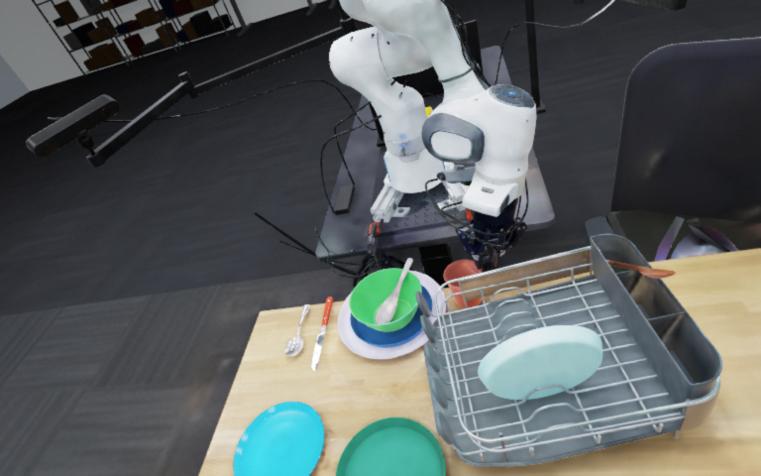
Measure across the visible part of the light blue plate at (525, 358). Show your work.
Physical span ≈ 17.6 cm
Edge pixels: (478, 375), (602, 347)
Span in pixels = √((602 − 478)² + (375 − 347)²) = 127 px
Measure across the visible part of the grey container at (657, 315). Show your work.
Physical span ≈ 30.3 cm
Edge pixels: (606, 234), (707, 394)
Span in pixels = √((707 − 606)² + (394 − 234)²) = 189 px
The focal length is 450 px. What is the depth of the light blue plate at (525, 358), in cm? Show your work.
Distance = focal length × physical span ÷ span in pixels = 450 × 17.6 ÷ 127 = 62.4 cm
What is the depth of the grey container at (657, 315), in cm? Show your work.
Distance = focal length × physical span ÷ span in pixels = 450 × 30.3 ÷ 189 = 72.1 cm
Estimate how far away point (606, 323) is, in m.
0.789
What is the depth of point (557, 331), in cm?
60.3
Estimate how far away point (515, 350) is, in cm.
61.0
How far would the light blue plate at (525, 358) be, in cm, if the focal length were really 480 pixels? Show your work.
Distance = focal length × physical span ÷ span in pixels = 480 × 17.6 ÷ 127 = 66.5 cm
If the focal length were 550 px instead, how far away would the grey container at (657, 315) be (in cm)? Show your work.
Distance = focal length × physical span ÷ span in pixels = 550 × 30.3 ÷ 189 = 88.2 cm
